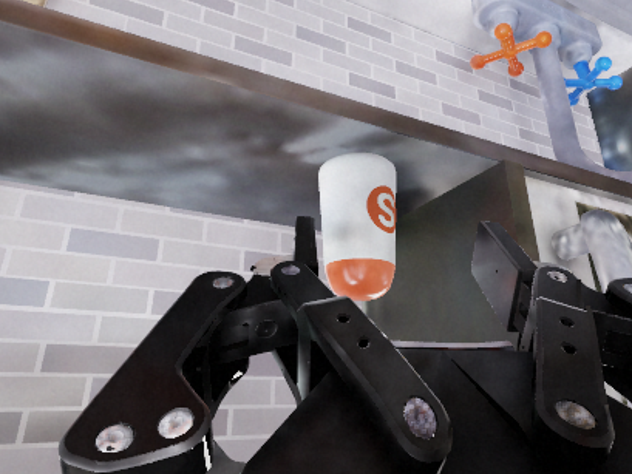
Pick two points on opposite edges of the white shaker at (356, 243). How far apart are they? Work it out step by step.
Real span ≈ 6.1 cm
Edge pixels: (356, 153), (356, 301)
Span in pixels = 301 - 153 = 148 px
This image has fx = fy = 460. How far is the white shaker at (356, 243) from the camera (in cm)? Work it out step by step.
Distance = focal length · real span / span in pixels = 460 · 6.1 / 148 = 19.0 cm
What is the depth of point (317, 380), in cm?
10.3
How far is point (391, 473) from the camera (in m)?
0.069
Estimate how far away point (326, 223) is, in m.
0.192
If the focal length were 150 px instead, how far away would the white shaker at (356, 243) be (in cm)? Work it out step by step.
Distance = focal length · real span / span in pixels = 150 · 6.1 / 148 = 6.2 cm
